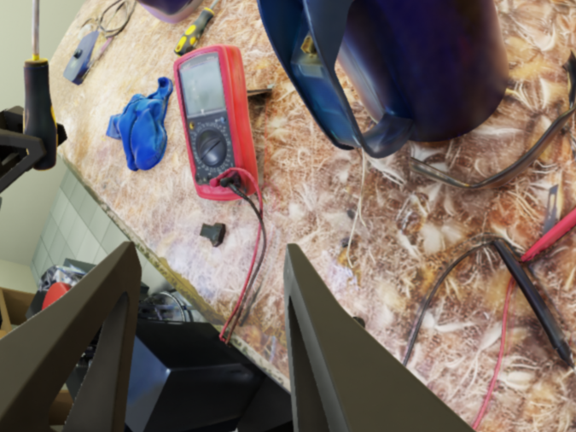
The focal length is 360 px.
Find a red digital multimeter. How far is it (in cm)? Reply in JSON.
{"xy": [208, 145], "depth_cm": 39.8}
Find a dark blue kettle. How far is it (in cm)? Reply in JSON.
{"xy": [427, 52], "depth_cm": 20.7}
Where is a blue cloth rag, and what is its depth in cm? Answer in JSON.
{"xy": [142, 131], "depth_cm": 56.1}
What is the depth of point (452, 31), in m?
0.192
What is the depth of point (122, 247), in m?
0.096
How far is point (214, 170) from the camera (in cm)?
40.9
